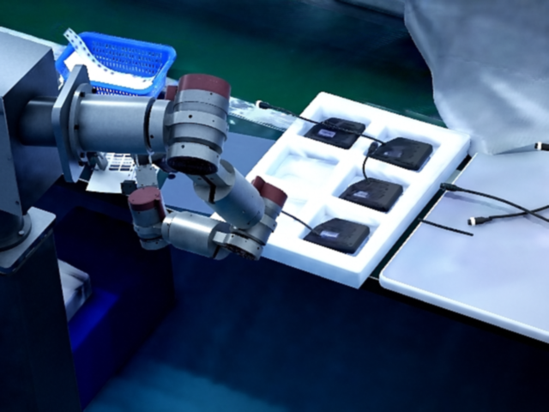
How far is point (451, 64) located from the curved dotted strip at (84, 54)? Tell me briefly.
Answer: About 83 cm.
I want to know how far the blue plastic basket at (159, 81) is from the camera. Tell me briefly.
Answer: Somewhere near 483 cm.
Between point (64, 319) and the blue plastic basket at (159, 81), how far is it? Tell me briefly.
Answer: 69 cm
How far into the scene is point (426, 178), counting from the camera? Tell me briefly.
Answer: Looks like 458 cm.
